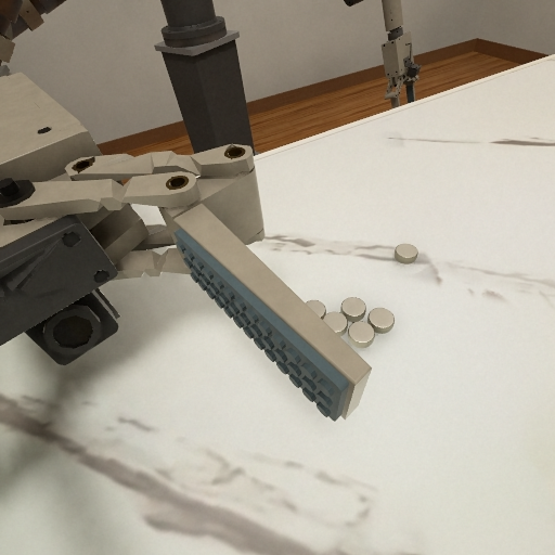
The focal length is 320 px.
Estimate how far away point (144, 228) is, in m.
0.107
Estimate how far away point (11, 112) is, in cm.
10.7
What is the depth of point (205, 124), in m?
0.753
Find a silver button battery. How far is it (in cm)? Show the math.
Location: (360, 337)
Edge pixels: (361, 320), (361, 347)
Span in pixels = 347 - 320 = 27 px
Real span ≈ 1.2 cm
Distance from the camera = focal length * real span / span in pixels = 320 * 1.2 / 27 = 14.2 cm
